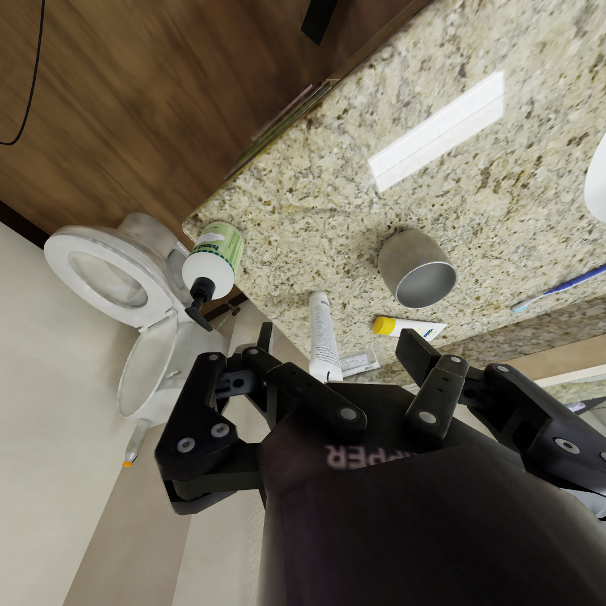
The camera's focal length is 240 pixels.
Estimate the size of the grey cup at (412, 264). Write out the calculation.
True size ≈ 12.1 cm
Opposite edges: (393, 235), (437, 302)
Size in the image = √((437 − 393)² + (302 − 235)²) = 80 px
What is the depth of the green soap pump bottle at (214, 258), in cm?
30.9
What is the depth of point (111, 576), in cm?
77.8
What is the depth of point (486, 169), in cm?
31.7
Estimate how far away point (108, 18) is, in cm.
73.2
